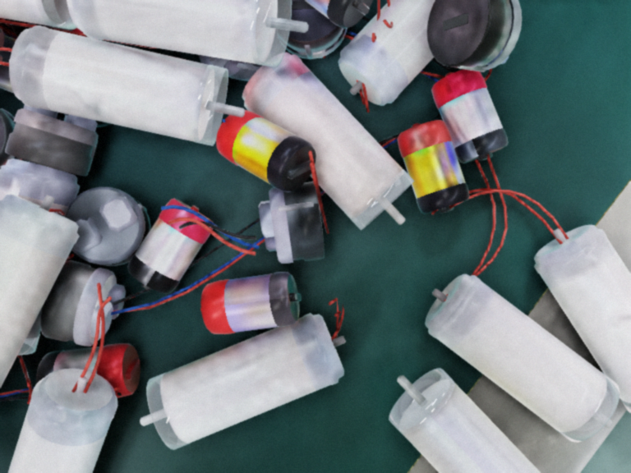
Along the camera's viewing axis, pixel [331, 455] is 0.178 m out.
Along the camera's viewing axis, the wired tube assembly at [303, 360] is 0.159 m out.
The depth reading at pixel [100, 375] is 0.162 m.
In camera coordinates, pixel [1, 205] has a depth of 0.144 m.
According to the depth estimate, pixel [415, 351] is 0.180 m from the camera.
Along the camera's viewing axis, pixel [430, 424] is 0.157 m out.
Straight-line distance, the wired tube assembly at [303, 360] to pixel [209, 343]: 0.035 m.
